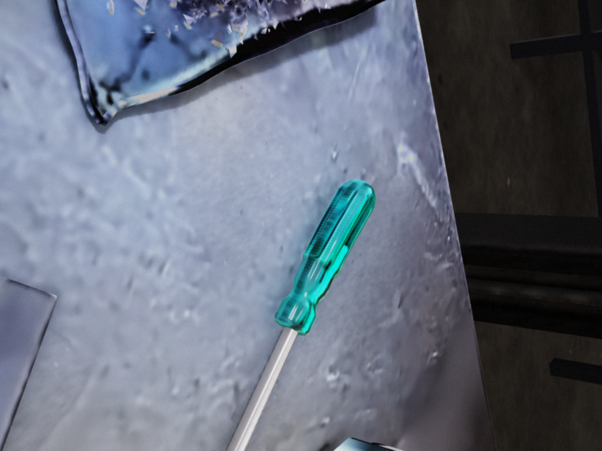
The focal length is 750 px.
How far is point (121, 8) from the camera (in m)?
0.32
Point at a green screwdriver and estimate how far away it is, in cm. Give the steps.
Position in the image: (339, 240)
Opposite edges: (278, 307), (312, 324)
Size in pixels = sqrt((312 - 278)^2 + (324 - 307)^2) = 38 px
Physical size ≈ 2.0 cm
Depth = focal length * physical size / size in pixels = 750 * 2.0 / 38 = 39.5 cm
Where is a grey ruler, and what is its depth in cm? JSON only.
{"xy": [3, 349], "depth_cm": 28.8}
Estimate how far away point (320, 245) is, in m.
0.40
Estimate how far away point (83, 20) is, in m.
0.30
